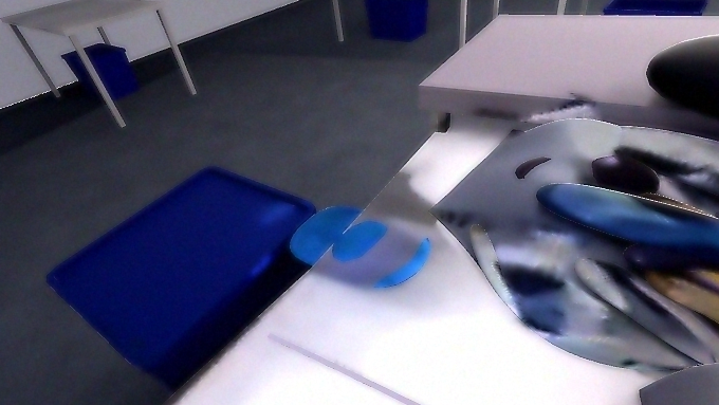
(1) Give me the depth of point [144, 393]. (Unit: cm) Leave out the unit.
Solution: 141.2
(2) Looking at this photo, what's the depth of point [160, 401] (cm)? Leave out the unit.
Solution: 138.2
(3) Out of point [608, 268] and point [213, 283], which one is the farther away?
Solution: point [213, 283]
